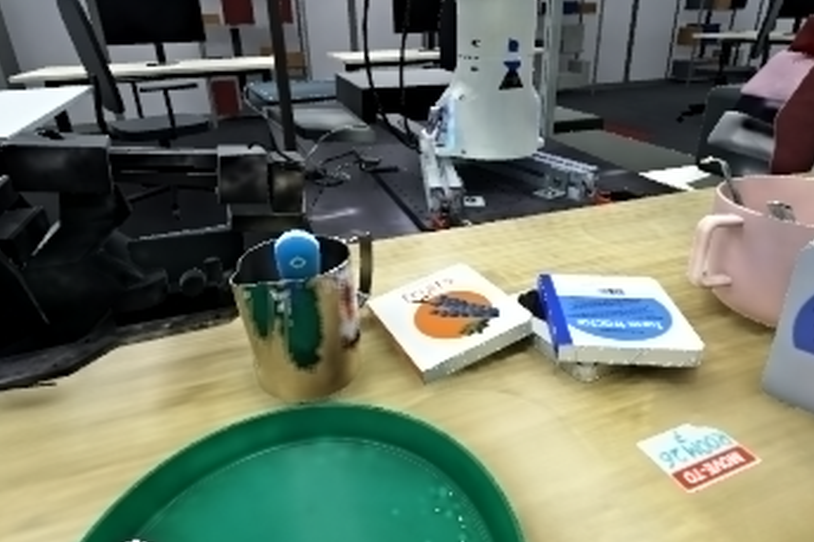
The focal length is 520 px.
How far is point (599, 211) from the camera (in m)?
0.619
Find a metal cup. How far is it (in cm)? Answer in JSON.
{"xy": [301, 368], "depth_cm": 31.2}
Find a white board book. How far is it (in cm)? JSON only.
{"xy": [462, 330], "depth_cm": 36.0}
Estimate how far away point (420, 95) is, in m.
1.348
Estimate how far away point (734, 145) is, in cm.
121.2
